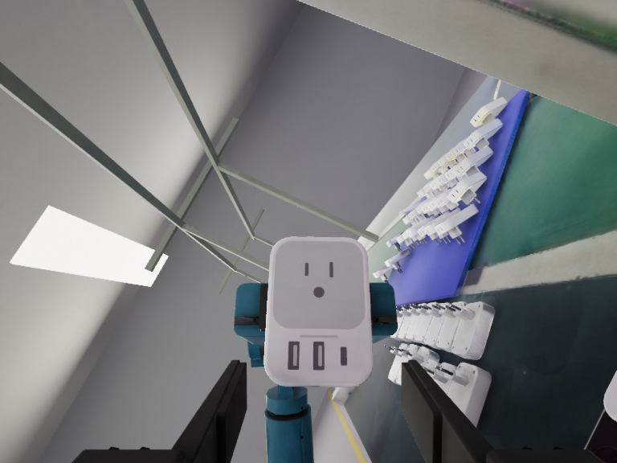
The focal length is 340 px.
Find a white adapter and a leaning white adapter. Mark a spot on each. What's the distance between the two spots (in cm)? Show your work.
White adapter: at (312, 335), depth ≈ 19.0 cm
Leaning white adapter: at (477, 136), depth ≈ 81.0 cm
Offset in the image plane ≈ 48.5 cm
Depth offset = 81.0 - 19.0 = 62.0 cm
Distance = √(offset in the image plane² + depth offset²) = √(48.5² + 62.0²) = 78.7 cm
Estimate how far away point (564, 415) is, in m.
0.324
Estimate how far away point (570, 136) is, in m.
0.550
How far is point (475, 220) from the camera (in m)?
0.725
